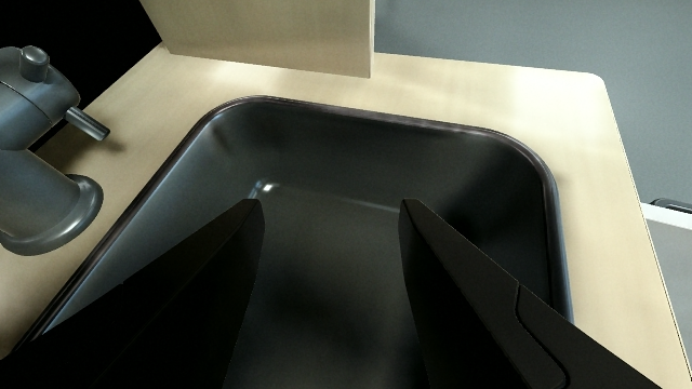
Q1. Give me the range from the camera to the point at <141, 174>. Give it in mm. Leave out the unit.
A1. 171

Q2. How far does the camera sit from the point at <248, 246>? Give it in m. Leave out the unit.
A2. 0.067

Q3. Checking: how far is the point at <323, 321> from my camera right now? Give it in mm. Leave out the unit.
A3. 191

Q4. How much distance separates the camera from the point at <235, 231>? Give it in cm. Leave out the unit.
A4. 6.1

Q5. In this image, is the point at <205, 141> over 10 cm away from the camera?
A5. yes

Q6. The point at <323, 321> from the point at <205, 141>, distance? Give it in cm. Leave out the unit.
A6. 14.1

